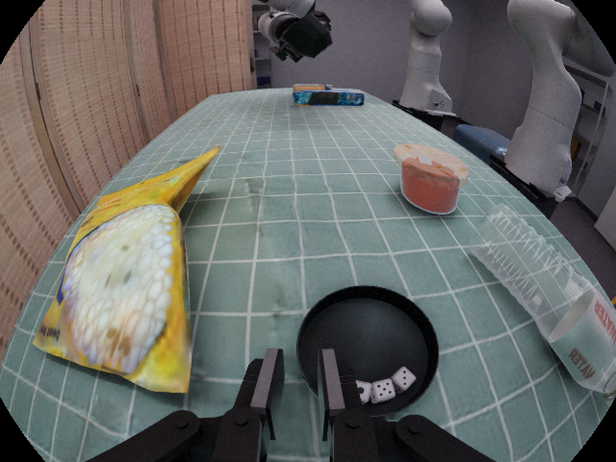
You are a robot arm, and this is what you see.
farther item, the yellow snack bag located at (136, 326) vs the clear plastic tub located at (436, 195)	the clear plastic tub
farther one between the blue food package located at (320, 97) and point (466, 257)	the blue food package located at (320, 97)
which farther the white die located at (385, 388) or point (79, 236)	point (79, 236)
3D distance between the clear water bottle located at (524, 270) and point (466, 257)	6.6 cm
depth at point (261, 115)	55.2 cm
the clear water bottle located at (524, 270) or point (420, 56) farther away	point (420, 56)
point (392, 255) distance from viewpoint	19.5 cm
